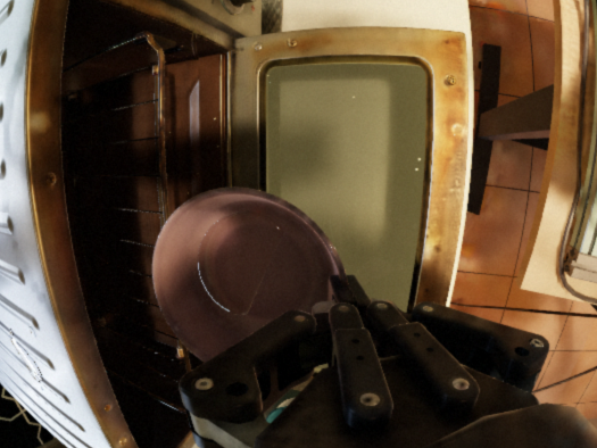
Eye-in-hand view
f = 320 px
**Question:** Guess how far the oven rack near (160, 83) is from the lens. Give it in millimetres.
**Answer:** 188 mm

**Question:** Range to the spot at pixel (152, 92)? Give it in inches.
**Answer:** 11.0 in

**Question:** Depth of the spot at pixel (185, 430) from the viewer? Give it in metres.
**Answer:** 0.228 m

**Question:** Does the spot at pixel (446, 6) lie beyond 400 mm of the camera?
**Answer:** no

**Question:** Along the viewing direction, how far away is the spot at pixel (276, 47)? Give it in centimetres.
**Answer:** 23.7 cm

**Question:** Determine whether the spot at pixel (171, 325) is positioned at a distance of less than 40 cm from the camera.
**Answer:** yes

